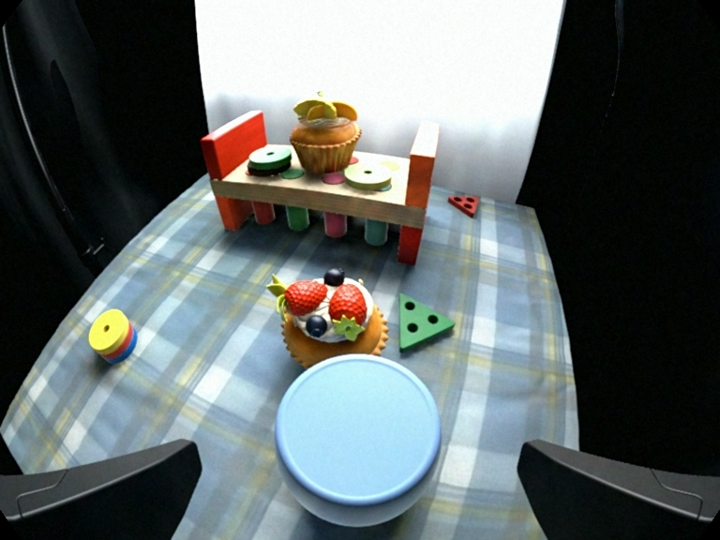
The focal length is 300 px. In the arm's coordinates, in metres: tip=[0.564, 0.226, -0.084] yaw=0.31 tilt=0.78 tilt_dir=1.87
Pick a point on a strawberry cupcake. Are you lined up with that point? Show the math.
Strawberry cupcake: at (321, 333)
Spot straight below the gripper: (358, 479)
Offset right in the image ≈ -0.020 m
Offset up in the image ≈ 0.081 m
Image right, in the arm's axes = (cos(yaw), sin(yaw)) = (cos(0.31), sin(0.31)) = (0.952, 0.305)
Image up, in the arm's axes = (-sin(yaw), cos(yaw)) = (-0.305, 0.952)
Move = offset right · image right + offset up · image up = -0.020 · (0.952, 0.305) + 0.081 · (-0.305, 0.952) = (-0.044, 0.071) m
New position = tip + move = (0.564, 0.226) + (-0.044, 0.071) = (0.520, 0.297) m
Length of the move = √((-0.044)² + 0.071²) = 0.084 m
Lined up (within 0.02 m)? 0.084 ≥ 0.02, so no
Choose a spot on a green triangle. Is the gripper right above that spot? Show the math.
Green triangle: at (408, 319)
Spot straight below the gripper: (358, 479)
Offset right in the image ≈ 0.039 m
Offset up in the image ≈ 0.126 m
Image right, in the arm's axes = (cos(yaw), sin(yaw)) = (cos(0.31), sin(0.31)) = (0.952, 0.305)
Image up, in the arm's axes = (-sin(yaw), cos(yaw)) = (-0.305, 0.952)
Move = offset right · image right + offset up · image up = 0.039 · (0.952, 0.305) + 0.126 · (-0.305, 0.952) = (-0.001, 0.132) m
New position = tip + move = (0.564, 0.226) + (-0.001, 0.132) = (0.563, 0.358) m
Length of the move = √((-0.001)² + 0.132²) = 0.132 m
Lined up (within 0.02 m)? 0.132 ≥ 0.02, so no
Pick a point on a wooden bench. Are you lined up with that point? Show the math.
Wooden bench: at (237, 136)
Spot straight below the gripper: (358, 479)
Offset right in the image ≈ -0.128 m
Offset up in the image ≈ 0.282 m
Image right, in the arm's axes = (cos(yaw), sin(yaw)) = (cos(0.31), sin(0.31)) = (0.952, 0.305)
Image up, in the arm's axes = (-sin(yaw), cos(yaw)) = (-0.305, 0.952)
Move = offset right · image right + offset up · image up = -0.128 · (0.952, 0.305) + 0.282 · (-0.305, 0.952) = (-0.208, 0.229) m
New position = tip + move = (0.564, 0.226) + (-0.208, 0.229) = (0.356, 0.455) m
Length of the move = √((-0.208)² + 0.229²) = 0.309 m
Lined up (within 0.02 m)? 0.309 ≥ 0.02, so no
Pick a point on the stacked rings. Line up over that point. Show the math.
Stacked rings: at (108, 333)
Spot straight below the gripper: (358, 479)
Offset right in the image ≈ -0.210 m
Offset up in the image ≈ 0.084 m
Image right, in the arm's axes = (cos(yaw), sin(yaw)) = (cos(0.31), sin(0.31)) = (0.952, 0.305)
Image up, in the arm's axes = (-sin(yaw), cos(yaw)) = (-0.305, 0.952)
Move = offset right · image right + offset up · image up = -0.210 · (0.952, 0.305) + 0.084 · (-0.305, 0.952) = (-0.226, 0.016) m
New position = tip + move = (0.564, 0.226) + (-0.226, 0.016) = (0.338, 0.242) m
Length of the move = √((-0.226)² + 0.016²) = 0.227 m
Lined up to begin with (within 0.02 m)? 0.227 ≥ 0.02, so no
